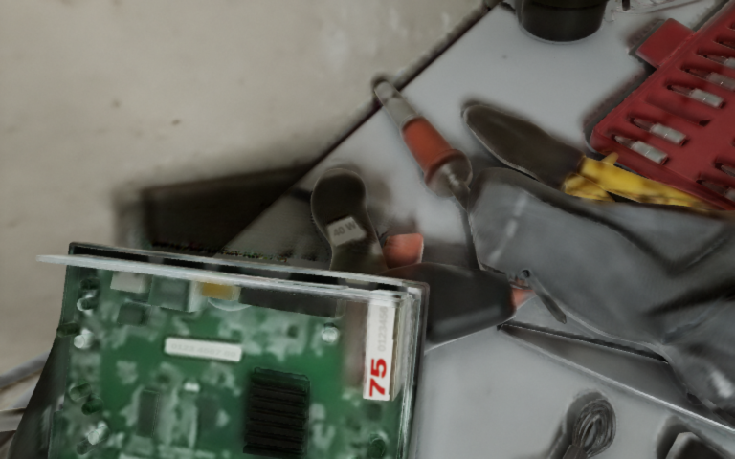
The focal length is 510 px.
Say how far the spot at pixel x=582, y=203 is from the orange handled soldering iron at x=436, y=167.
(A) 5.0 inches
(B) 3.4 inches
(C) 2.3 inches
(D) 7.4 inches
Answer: (B) 3.4 inches
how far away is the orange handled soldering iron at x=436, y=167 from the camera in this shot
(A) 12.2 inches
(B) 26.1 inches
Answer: (A) 12.2 inches
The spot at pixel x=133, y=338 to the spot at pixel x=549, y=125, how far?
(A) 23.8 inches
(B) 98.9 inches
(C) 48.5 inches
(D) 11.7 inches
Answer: (D) 11.7 inches
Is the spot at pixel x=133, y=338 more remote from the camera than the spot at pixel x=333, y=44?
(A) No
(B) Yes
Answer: (A) No
